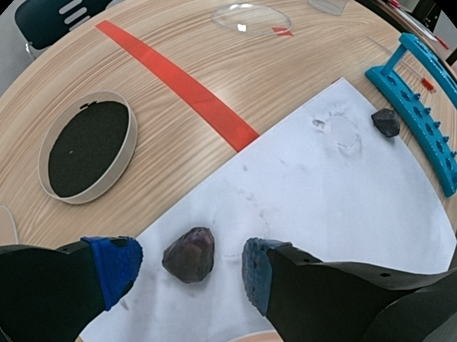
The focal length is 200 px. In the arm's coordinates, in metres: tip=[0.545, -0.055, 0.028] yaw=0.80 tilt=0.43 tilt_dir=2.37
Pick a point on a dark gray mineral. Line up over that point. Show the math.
Dark gray mineral: at (385, 127)
Where the gripper would land: (195, 248)
Gap right in the image ≈ 0.147 m
Gap up in the image ≈ 0.087 m
Image right, in the arm's axes = (cos(yaw), sin(yaw)) = (cos(0.80), sin(0.80)) = (0.697, 0.717)
Image up, in the arm's axes = (-sin(yaw), cos(yaw)) = (-0.717, 0.697)
Move = gap right × image right + gap up × image up = 0.147 × (0.697, 0.717) + 0.087 × (-0.717, 0.697) = (0.040, 0.166) m
Goal = tip + move = (0.545, -0.055) + (0.040, 0.166) = (0.585, 0.111) m
Length of the move = √(0.040² + 0.166²) = 0.171 m
Lined up already (within 0.02 m)? 0.171 ≥ 0.02, so no
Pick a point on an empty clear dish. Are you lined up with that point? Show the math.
Empty clear dish: at (249, 20)
Where the gripper would land: (195, 248)
Gap right in the image ≈ 0.041 m
Gap up in the image ≈ 0.226 m
Image right, in the arm's axes = (cos(yaw), sin(yaw)) = (cos(0.80), sin(0.80)) = (0.697, 0.717)
Image up, in the arm's axes = (-sin(yaw), cos(yaw)) = (-0.717, 0.697)
Move = gap right × image right + gap up × image up = 0.041 × (0.697, 0.717) + 0.226 × (-0.717, 0.697) = (-0.133, 0.187) m
Goal = tip + move = (0.545, -0.055) + (-0.133, 0.187) = (0.412, 0.132) m
Length of the move = √((-0.133)² + 0.187²) = 0.229 m
Lined up (within 0.02 m)? 0.229 ≥ 0.02, so no
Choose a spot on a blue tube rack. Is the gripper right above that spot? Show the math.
Blue tube rack: at (427, 139)
Where the gripper would land: (195, 248)
Gap right in the image ≈ 0.216 m
Gap up in the image ≈ 0.086 m
Image right, in the arm's axes = (cos(yaw), sin(yaw)) = (cos(0.80), sin(0.80)) = (0.697, 0.717)
Image up, in the arm's axes = (-sin(yaw), cos(yaw)) = (-0.717, 0.697)
Move = gap right × image right + gap up × image up = 0.216 × (0.697, 0.717) + 0.086 × (-0.717, 0.697) = (0.089, 0.215) m
Goal = tip + move = (0.545, -0.055) + (0.089, 0.215) = (0.634, 0.160) m
Length of the move = √(0.089² + 0.215²) = 0.233 m
Lined up (within 0.02 m)? 0.233 ≥ 0.02, so no
